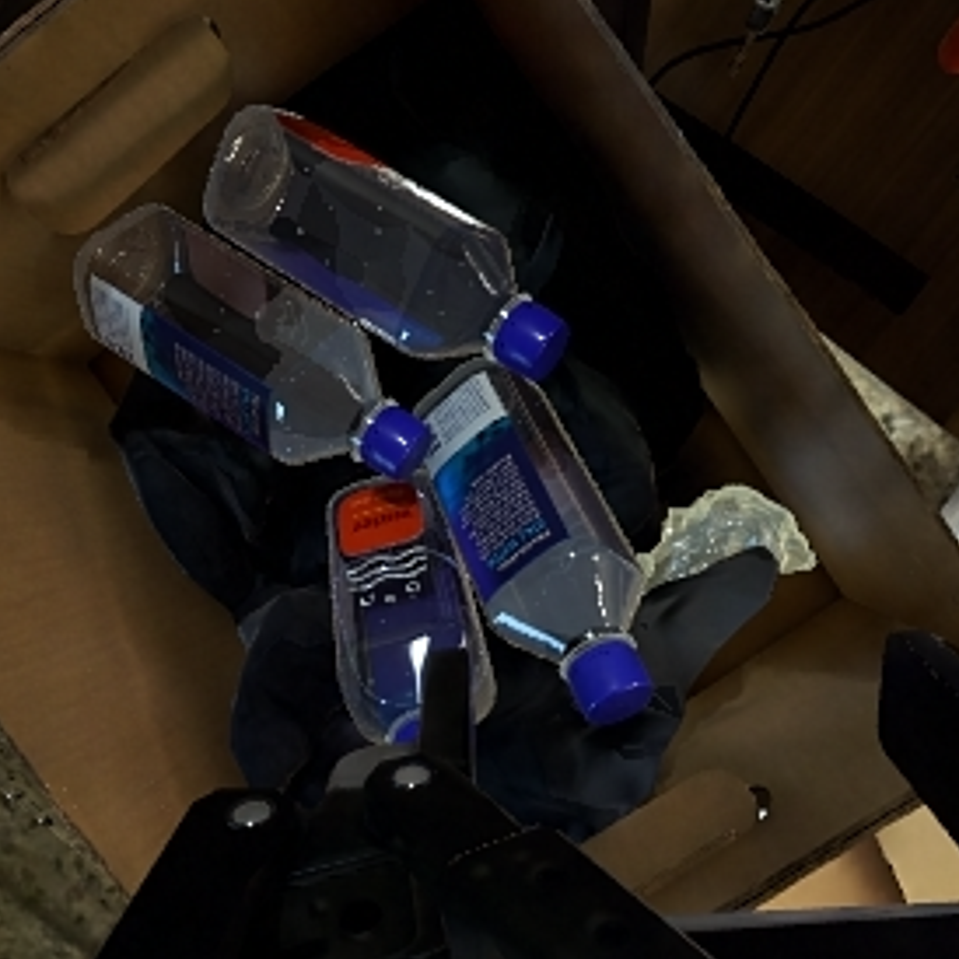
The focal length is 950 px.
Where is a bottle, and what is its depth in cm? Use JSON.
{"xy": [292, 204], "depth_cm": 41.8}
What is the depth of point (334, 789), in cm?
12.3
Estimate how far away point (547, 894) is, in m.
0.086
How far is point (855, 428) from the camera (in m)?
0.324
